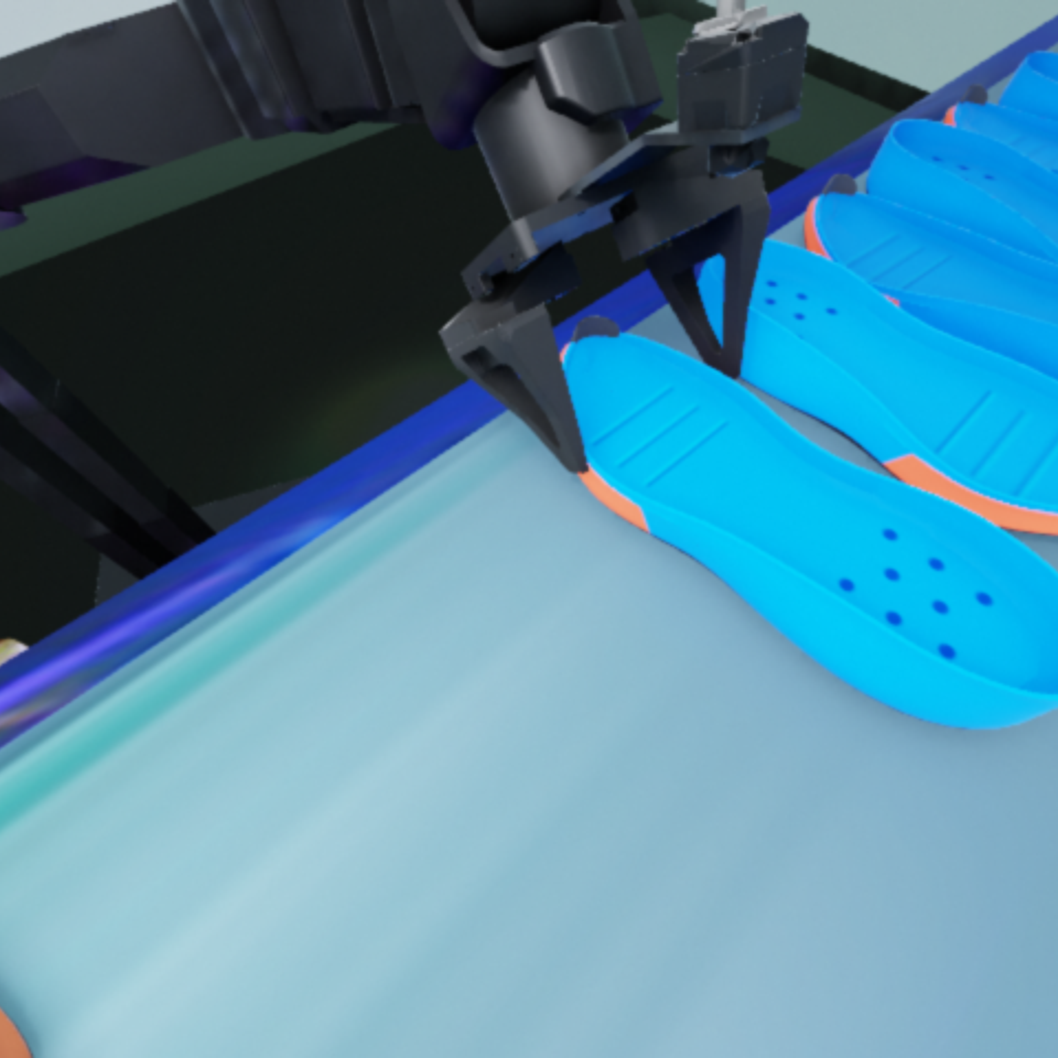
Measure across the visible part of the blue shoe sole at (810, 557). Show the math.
True size ≈ 7.5 cm
Opposite edges: (773, 626), (861, 467)
Size in pixels = √((861 - 773)² + (626 - 467)²) = 182 px
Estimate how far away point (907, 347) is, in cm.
27.3
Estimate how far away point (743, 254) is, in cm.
23.6
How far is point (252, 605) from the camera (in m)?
0.23
